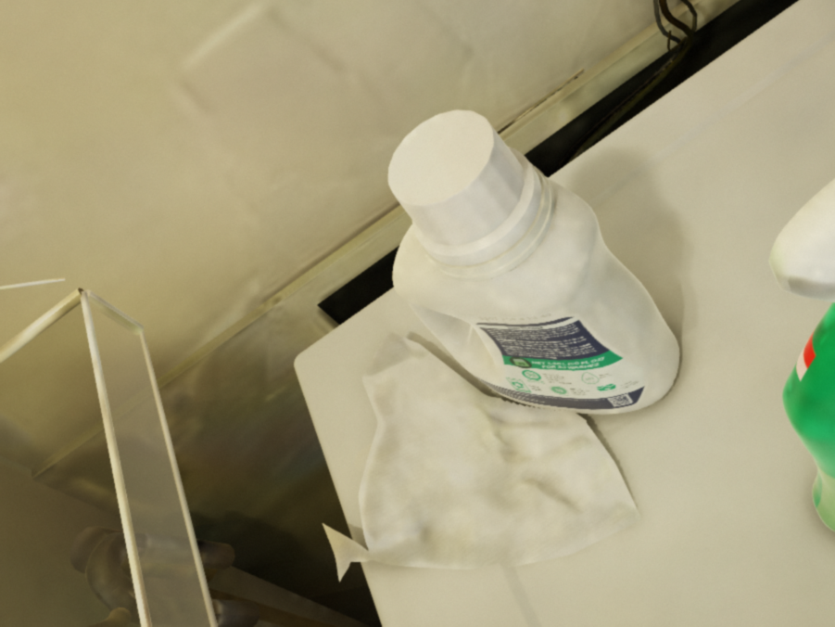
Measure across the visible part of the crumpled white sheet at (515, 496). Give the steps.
Physical size: about 16.8 cm
Edge pixels: (368, 457), (626, 527)
Size in the image = sqrt((626 - 368)^2 + (527 - 457)^2) = 267 px
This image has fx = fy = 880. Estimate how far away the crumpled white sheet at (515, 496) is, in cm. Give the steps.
Depth = focal length * physical size / size in the image = 880 * 16.8 / 267 = 55.4 cm
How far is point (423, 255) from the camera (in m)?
0.467
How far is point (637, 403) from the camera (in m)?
0.536
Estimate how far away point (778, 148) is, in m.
0.602
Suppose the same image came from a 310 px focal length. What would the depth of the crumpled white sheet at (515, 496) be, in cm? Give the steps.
Depth = focal length * physical size / size in the image = 310 * 16.8 / 267 = 19.5 cm
